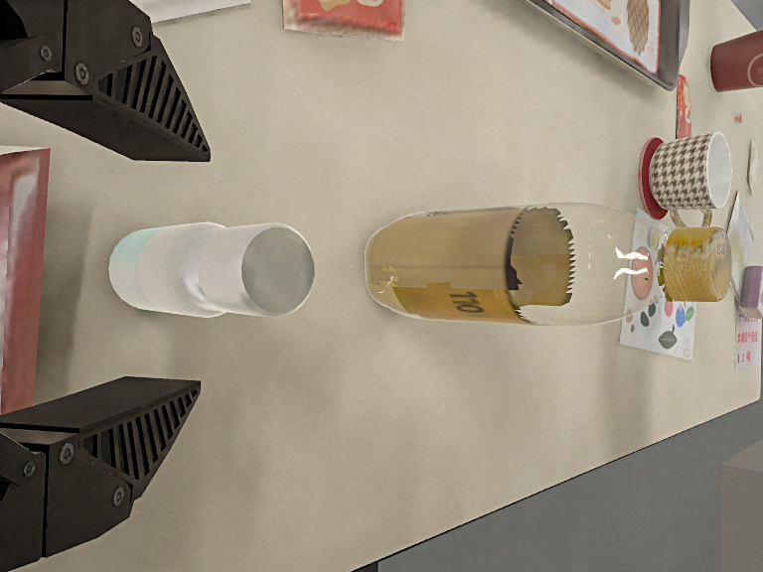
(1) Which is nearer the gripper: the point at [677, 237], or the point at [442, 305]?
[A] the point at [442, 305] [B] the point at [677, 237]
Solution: [A]
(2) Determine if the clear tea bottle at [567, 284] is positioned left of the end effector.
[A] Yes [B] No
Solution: [B]
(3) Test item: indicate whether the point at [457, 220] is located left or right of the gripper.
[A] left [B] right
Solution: [B]
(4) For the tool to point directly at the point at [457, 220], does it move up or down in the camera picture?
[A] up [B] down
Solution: [A]
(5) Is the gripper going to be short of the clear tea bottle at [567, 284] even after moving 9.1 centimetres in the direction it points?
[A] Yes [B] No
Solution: [B]
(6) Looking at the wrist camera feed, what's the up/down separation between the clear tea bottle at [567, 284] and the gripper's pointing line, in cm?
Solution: Down by 0.5 centimetres
